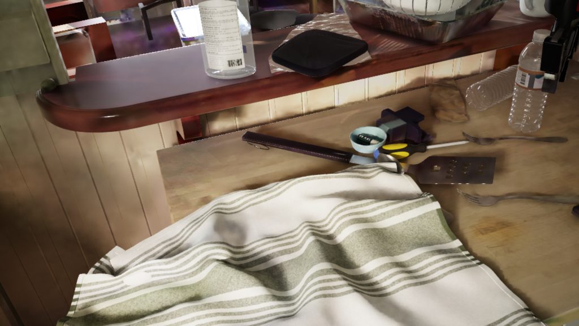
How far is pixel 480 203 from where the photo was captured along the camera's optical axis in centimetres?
81.4

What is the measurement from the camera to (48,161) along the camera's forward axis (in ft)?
3.415

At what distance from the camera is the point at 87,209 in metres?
1.127

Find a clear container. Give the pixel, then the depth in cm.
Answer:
(217, 19), 86.2 cm

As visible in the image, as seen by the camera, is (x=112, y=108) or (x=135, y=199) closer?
(x=112, y=108)

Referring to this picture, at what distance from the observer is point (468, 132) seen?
1010mm

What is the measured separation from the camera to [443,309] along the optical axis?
2.106ft

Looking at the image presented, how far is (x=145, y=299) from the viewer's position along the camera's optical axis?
0.695 meters

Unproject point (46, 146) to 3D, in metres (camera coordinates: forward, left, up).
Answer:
(1.024, 0.501, 0.033)

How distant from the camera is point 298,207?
2.713ft

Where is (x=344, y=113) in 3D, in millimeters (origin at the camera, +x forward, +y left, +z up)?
(1119, -124, 111)

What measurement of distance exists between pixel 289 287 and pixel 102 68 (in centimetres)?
63.2

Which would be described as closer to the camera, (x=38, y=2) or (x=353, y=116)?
(x=38, y=2)

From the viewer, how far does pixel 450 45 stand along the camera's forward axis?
1008mm

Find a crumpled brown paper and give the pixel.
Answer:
(446, 103)

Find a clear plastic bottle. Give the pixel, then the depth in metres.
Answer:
(487, 87), 1.041 metres

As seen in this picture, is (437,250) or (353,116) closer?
(437,250)

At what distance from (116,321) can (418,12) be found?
31.88 inches

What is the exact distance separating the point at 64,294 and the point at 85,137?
43.8 cm

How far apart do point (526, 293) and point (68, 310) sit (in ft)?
3.517
